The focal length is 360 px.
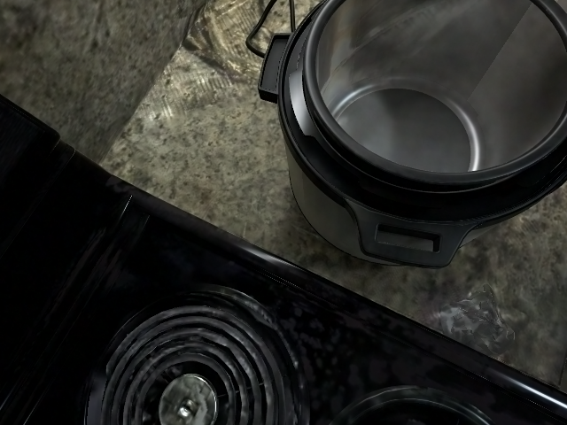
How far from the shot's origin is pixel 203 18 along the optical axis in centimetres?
57.0

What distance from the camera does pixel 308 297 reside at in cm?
37.0

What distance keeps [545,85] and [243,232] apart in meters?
0.333

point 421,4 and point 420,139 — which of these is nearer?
point 421,4

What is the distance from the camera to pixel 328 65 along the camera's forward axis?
13.06 inches

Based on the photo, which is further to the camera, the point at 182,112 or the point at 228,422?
the point at 182,112

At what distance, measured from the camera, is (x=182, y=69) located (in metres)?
0.543

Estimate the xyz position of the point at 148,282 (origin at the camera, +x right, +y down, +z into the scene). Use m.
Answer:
(-0.148, 0.077, 0.393)

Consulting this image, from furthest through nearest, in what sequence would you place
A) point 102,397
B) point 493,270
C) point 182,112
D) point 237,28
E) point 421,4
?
1. point 237,28
2. point 182,112
3. point 493,270
4. point 102,397
5. point 421,4

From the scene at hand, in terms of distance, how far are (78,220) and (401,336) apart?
36.5cm

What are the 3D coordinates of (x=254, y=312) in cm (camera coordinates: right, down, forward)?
(-3.0, 10.4, 37.6)

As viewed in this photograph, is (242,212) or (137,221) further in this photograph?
(242,212)

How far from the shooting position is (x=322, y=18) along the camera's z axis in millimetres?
277

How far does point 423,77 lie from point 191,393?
1.342ft

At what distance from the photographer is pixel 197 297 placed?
1.286 feet

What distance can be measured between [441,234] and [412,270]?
19.3 cm

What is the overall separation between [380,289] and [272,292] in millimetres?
131

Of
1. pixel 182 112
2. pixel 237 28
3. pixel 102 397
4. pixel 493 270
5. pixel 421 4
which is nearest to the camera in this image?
pixel 421 4

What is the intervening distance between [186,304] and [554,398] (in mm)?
360

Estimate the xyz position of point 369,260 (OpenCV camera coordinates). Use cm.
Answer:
(9.2, 5.1, 38.2)

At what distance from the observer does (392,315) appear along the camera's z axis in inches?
13.87

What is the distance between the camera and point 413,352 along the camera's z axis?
34.4 centimetres

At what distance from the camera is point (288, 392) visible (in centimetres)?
36.2
